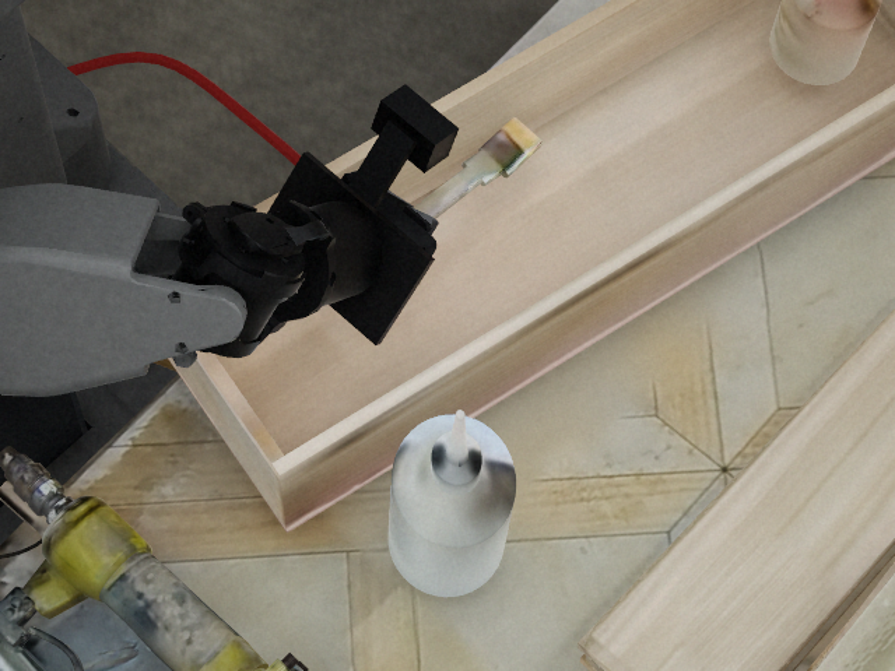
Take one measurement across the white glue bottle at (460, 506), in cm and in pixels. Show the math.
Actual size ≈ 7.1 cm
Opposite edges: (390, 502), (513, 509)
Size in the image = √((513 - 390)² + (509 - 502)²) = 123 px
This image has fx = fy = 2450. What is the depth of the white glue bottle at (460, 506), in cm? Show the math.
Distance = focal length × actual size / size in the image = 2450 × 7.1 / 123 = 141.4 cm
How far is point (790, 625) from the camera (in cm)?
143.0
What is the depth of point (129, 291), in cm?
128.8
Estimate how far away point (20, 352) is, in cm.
131.0
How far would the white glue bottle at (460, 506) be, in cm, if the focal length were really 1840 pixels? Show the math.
Distance = focal length × actual size / size in the image = 1840 × 7.1 / 123 = 106.2 cm
